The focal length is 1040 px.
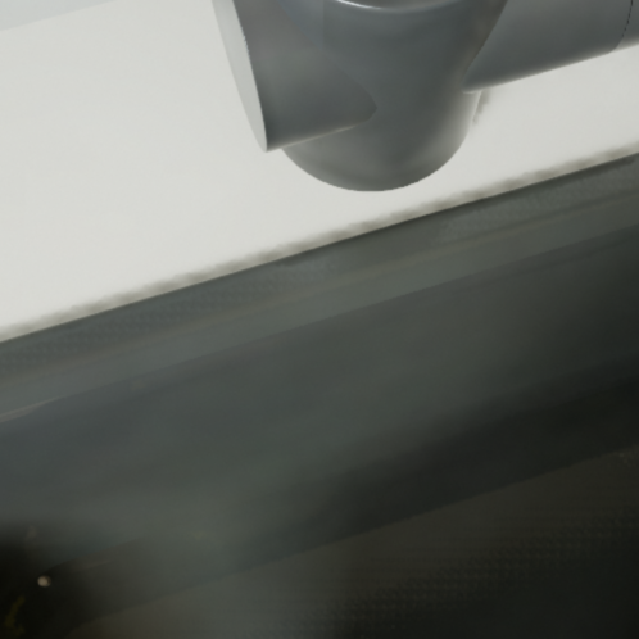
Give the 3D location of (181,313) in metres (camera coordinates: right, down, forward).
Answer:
(-0.020, -0.001, 0.152)

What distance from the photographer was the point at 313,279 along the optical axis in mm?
153

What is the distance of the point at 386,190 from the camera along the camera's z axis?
0.16m

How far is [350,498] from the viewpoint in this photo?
0.21 meters

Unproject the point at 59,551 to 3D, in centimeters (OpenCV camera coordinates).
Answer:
(-5.0, 4.4, 20.2)

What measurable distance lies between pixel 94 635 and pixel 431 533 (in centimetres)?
6.9

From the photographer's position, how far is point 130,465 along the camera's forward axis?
0.18 metres

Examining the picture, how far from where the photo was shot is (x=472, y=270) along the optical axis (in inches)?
6.11

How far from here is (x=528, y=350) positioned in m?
0.19

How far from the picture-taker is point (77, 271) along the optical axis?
16.1 centimetres

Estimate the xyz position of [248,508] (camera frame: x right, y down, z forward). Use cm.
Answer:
(-1.4, 3.7, 20.6)

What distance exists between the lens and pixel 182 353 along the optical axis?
0.498 ft

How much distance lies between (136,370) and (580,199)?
0.07m

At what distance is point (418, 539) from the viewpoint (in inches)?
8.20

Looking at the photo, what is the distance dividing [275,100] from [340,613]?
4.47 inches

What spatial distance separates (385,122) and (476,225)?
2.4cm
